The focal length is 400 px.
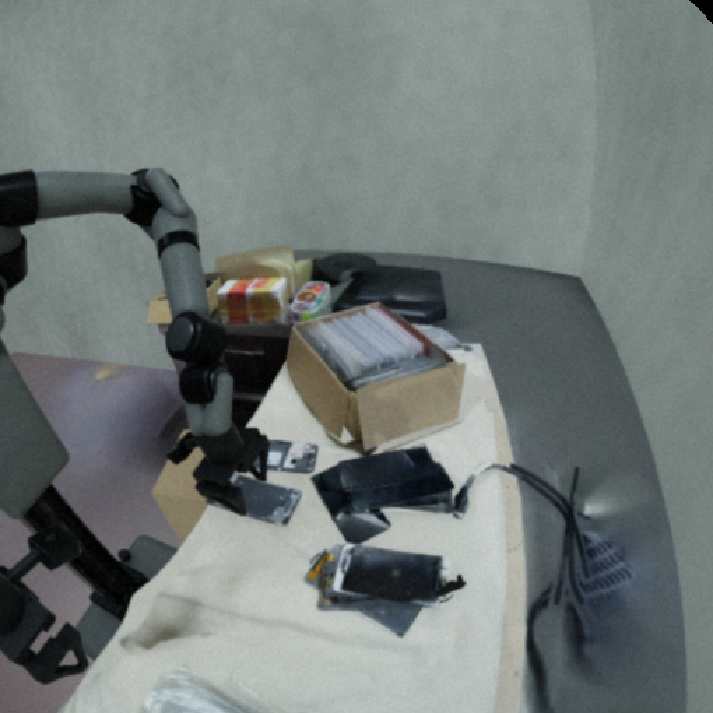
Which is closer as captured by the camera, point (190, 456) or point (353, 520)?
point (353, 520)

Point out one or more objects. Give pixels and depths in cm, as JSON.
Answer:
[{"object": "brown cardboard packing box", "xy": [418, 397], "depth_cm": 68.7}, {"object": "black phone screen", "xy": [435, 587], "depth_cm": 44.6}]

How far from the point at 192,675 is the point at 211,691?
34 millimetres

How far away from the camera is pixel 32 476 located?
0.472m

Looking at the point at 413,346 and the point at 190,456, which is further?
the point at 190,456

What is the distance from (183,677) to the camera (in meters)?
0.329

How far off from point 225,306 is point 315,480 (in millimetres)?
631

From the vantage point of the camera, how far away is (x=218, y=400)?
0.472 metres

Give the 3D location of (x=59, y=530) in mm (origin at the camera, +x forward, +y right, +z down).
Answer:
(283, -290, 165)

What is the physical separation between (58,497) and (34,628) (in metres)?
0.555

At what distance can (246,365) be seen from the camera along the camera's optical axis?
1.181 meters

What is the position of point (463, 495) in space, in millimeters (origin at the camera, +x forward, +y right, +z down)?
(577, 172, 209)

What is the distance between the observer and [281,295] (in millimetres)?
1068

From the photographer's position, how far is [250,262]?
1244 mm

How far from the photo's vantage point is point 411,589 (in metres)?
0.446

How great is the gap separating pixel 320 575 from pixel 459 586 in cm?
18.7

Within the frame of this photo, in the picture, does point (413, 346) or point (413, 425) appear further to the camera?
point (413, 346)

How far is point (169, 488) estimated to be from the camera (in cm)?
96.3
